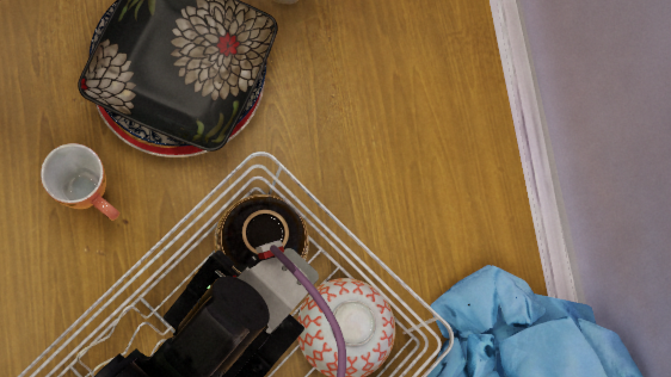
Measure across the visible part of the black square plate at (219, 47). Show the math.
Physical span ≈ 19.6 cm
Opposite edges: (106, 24), (252, 91)
Span in pixels = √((252 − 106)² + (91 − 24)²) = 161 px
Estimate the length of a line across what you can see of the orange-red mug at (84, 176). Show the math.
Physical span ≈ 6.9 cm
Opposite edges: (74, 208), (93, 150)
Span in pixels = √((93 − 74)² + (208 − 150)²) = 61 px
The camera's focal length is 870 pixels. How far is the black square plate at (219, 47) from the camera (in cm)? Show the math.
Depth = focal length × physical span ÷ span in pixels = 870 × 19.6 ÷ 161 = 105.9 cm
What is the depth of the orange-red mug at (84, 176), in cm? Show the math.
Depth = focal length × physical span ÷ span in pixels = 870 × 6.9 ÷ 61 = 98.4 cm
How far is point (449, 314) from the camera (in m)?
1.046
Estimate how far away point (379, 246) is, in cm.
108.1
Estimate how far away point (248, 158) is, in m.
0.973
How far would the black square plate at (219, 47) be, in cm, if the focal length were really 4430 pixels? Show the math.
Depth = focal length × physical span ÷ span in pixels = 4430 × 19.6 ÷ 161 = 539.3 cm
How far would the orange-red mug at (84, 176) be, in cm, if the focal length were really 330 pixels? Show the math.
Depth = focal length × physical span ÷ span in pixels = 330 × 6.9 ÷ 61 = 37.3 cm
